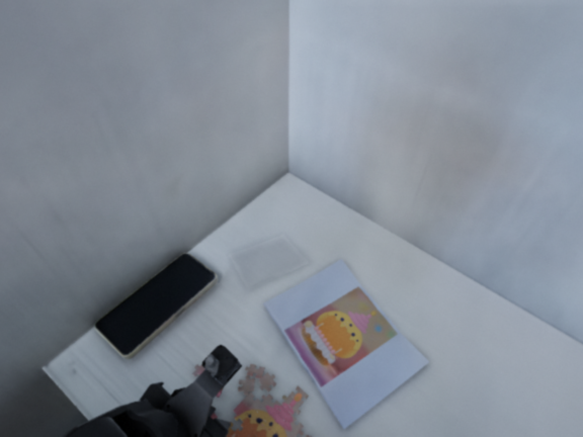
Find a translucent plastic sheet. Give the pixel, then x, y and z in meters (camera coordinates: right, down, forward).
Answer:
[261,267], at (-0.047, 0.080, 0.643)

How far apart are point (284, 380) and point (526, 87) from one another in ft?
1.538

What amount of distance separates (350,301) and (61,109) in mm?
443

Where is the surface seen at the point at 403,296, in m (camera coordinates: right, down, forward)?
(0.180, 0.126, 0.609)

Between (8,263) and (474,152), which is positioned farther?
(474,152)

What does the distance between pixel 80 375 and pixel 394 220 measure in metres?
0.518

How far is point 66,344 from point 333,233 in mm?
429

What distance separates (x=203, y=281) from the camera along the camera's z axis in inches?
24.14

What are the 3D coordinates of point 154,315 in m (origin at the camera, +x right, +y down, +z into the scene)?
(-0.195, 0.139, 0.579)

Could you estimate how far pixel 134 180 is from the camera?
0.505 m

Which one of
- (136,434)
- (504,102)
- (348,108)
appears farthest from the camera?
(348,108)

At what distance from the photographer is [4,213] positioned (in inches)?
15.93

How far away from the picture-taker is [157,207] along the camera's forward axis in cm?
56.0

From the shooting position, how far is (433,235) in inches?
24.79

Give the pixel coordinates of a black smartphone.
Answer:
(150,301)

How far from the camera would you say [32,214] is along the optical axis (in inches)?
16.82

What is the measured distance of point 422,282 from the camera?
2.054 feet

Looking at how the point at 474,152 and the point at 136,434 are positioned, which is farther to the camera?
the point at 474,152

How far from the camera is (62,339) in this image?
547mm
